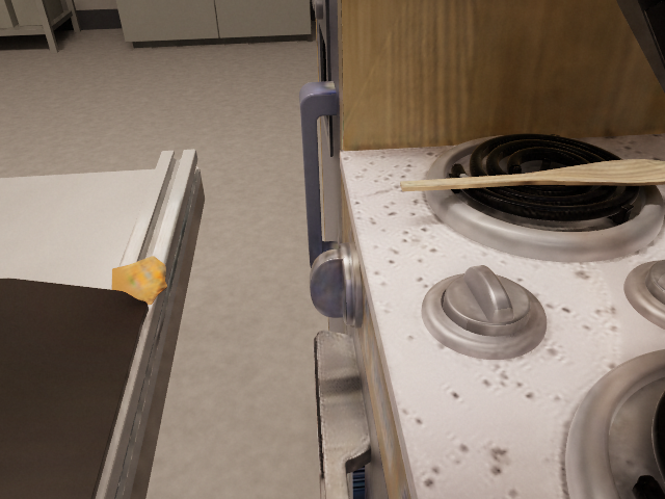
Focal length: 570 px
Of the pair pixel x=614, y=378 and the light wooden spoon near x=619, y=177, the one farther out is the light wooden spoon near x=619, y=177.
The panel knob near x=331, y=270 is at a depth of 0.351 m.
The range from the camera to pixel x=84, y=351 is 0.195 m.
